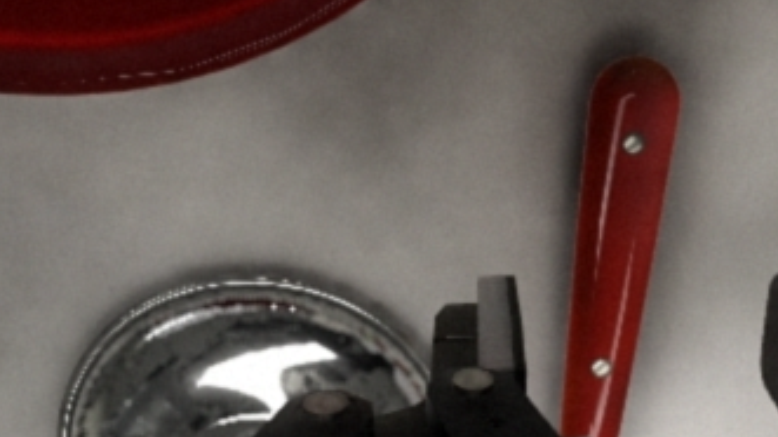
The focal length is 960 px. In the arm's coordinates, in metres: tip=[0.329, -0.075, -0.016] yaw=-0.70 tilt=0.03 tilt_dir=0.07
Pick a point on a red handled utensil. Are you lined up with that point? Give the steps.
Red handled utensil: pixel (616, 240)
Spot straight below the gripper: (606, 257)
Gap right in the picture ≈ 0.002 m
Gap up in the picture ≈ 0.004 m
Picture right, in the arm's axes = (cos(yaw), sin(yaw)) = (cos(-0.70), sin(-0.70)) = (0.765, -0.644)
Picture up, in the arm's axes = (-sin(yaw), cos(yaw)) = (0.644, 0.765)
Move = gap right × picture right + gap up × picture up = 0.002 × (0.765, -0.644) + 0.004 × (0.644, 0.765) = (0.004, 0.002) m
New position = tip + move = (0.329, -0.075) + (0.004, 0.002) = (0.333, -0.073) m
Length of the move = √(0.004² + 0.002²) = 0.004 m
Lined up (within 0.02 m)? 0.004 < 0.02, so yes
